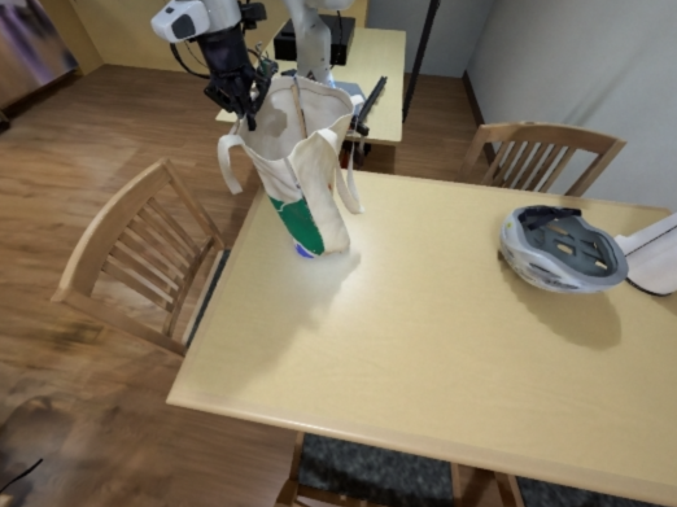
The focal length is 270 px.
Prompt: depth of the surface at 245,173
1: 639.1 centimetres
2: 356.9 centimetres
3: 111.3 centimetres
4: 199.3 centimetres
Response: 4

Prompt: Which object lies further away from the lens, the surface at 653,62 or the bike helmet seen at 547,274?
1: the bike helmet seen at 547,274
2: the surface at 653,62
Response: 2

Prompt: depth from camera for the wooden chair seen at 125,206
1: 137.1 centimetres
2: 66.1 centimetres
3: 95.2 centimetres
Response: 2

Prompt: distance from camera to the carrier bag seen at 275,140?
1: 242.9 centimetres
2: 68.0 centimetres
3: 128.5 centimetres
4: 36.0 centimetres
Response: 2

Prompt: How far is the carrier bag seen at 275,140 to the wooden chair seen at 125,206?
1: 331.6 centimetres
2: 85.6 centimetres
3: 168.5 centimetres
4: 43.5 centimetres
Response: 4

